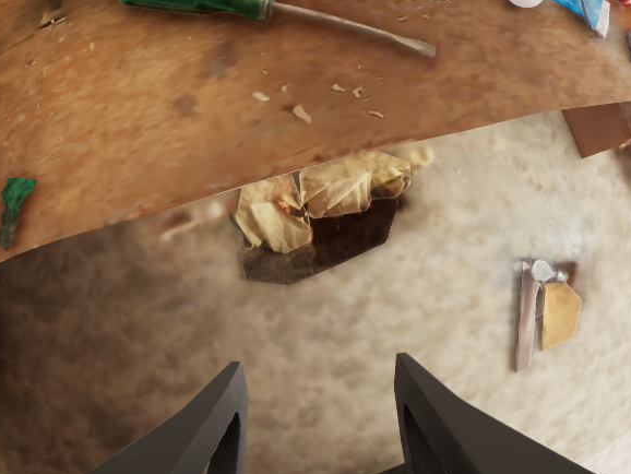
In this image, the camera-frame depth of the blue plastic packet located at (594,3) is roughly 24cm.
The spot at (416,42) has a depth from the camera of 22cm.
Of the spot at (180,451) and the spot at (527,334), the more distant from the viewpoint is the spot at (527,334).
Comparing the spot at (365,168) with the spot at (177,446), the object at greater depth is the spot at (365,168).
